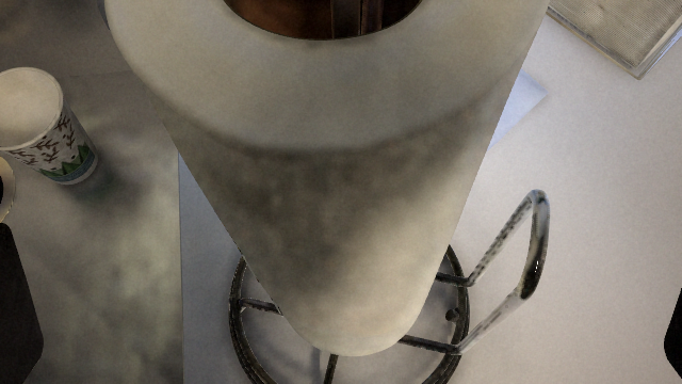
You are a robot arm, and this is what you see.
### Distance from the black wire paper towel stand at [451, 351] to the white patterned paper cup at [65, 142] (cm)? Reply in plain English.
A string stretched from the white patterned paper cup at [65, 142] to the black wire paper towel stand at [451, 351] would measure 42.2cm.

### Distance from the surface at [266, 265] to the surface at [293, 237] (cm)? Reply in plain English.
A string stretched from the surface at [293, 237] to the surface at [266, 265] would measure 4.6cm.

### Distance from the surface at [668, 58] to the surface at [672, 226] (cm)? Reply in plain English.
A string stretched from the surface at [672, 226] to the surface at [668, 58] would measure 15.3cm.

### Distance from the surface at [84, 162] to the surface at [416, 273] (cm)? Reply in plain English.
A string stretched from the surface at [416, 273] to the surface at [84, 162] would measure 51.1cm.

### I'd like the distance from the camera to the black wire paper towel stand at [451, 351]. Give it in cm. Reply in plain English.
Relative to the camera, the black wire paper towel stand at [451, 351] sits at a depth of 34.8cm.

